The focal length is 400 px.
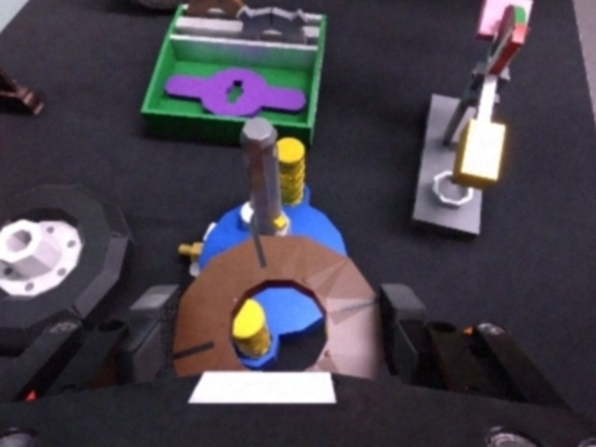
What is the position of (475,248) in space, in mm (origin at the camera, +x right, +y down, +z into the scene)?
(132, 19, 300)

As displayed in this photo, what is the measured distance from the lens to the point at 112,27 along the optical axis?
0.42m

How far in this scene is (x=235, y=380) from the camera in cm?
6.1

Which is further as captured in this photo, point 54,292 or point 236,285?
point 54,292

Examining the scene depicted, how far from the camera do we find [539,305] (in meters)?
0.28

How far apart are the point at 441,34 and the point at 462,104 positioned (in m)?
0.17

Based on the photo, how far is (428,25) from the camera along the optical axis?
0.43 m

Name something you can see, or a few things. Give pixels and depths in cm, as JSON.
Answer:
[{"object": "grey stand", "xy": [462, 180], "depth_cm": 25.3}, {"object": "flat rotor", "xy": [296, 22], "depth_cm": 33.4}, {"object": "brown ring disc", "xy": [365, 352], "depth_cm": 10.8}, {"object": "wheel", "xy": [5, 267], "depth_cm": 26.8}, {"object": "purple plate", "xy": [258, 93], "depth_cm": 34.4}]

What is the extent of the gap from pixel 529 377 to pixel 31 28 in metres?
0.53

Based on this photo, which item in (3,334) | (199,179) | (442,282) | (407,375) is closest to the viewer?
(407,375)

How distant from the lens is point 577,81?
0.39 metres

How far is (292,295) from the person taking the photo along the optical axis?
0.26 meters

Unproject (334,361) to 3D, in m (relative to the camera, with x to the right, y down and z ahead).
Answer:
(0.010, 0.036, 0.106)

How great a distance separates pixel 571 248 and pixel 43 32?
53.6cm

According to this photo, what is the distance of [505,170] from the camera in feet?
1.10

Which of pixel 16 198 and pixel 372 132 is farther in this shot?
pixel 372 132

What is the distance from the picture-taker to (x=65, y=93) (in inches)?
14.77

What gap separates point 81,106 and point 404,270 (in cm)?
32.2
